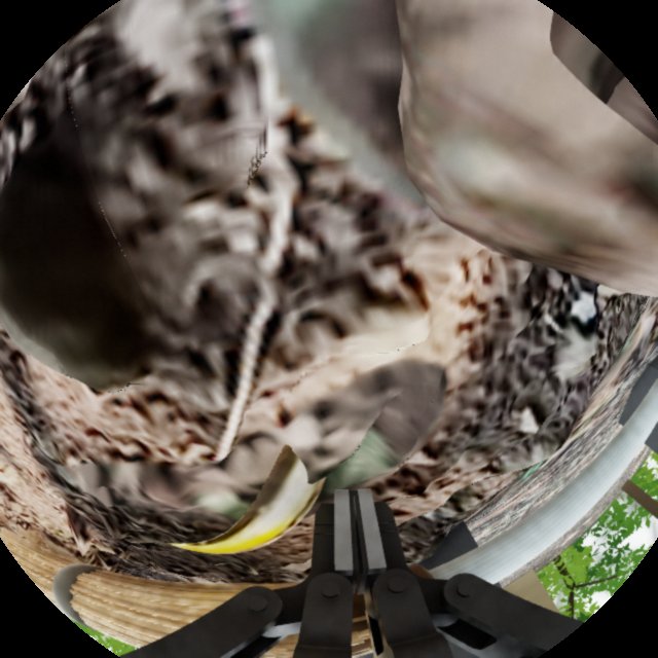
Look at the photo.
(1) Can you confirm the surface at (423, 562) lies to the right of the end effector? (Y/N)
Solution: Y
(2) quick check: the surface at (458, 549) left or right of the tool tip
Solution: Right, I think.
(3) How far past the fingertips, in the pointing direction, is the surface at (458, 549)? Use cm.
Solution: 4.3 centimeters.
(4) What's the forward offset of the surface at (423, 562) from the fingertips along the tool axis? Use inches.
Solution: Looks like 1.6 inches.
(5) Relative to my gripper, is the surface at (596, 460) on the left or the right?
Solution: Right, that's it.
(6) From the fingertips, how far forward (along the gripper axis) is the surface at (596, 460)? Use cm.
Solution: Something like 0.8 centimeters.
